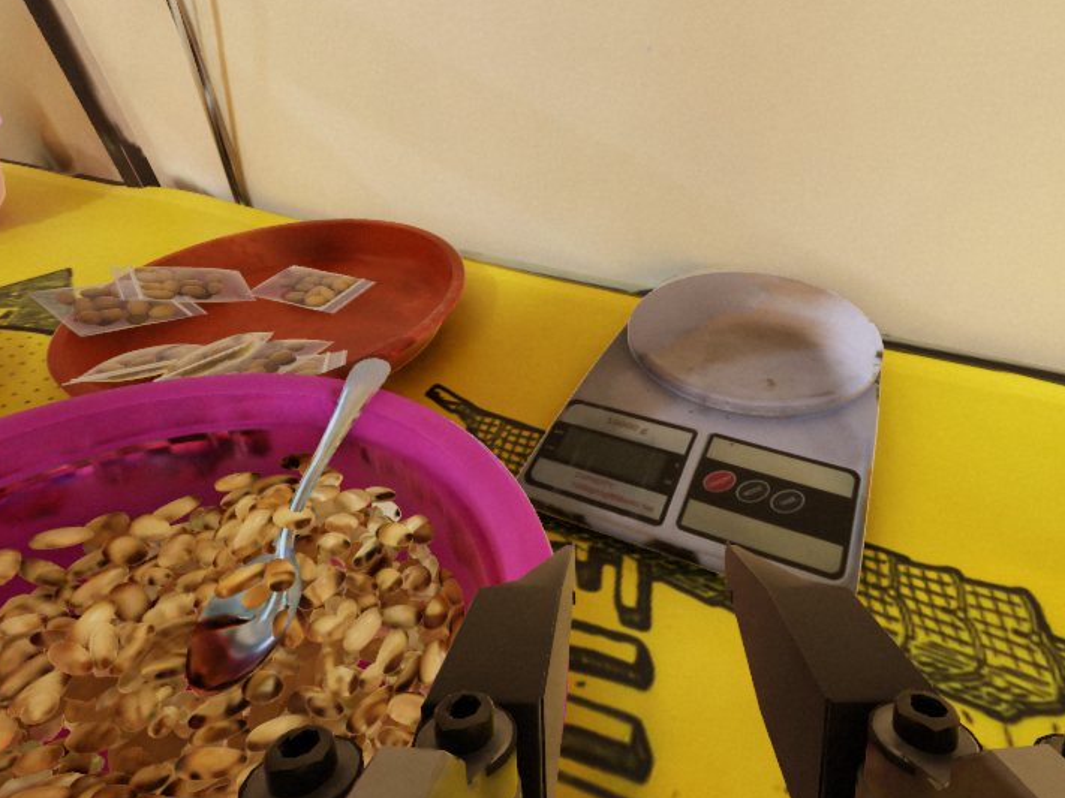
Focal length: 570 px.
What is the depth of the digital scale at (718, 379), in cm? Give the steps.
True size ≈ 15.6 cm
Opposite edges: (570, 397), (876, 444)
Apparent size = √((876 − 570)² + (444 − 397)²) = 310 px
Distance from the camera = focal length × true size ÷ apparent size = 570 × 15.6 ÷ 310 = 28.7 cm
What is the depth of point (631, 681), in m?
0.213
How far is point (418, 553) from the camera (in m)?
0.213
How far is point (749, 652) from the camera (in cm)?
9.5
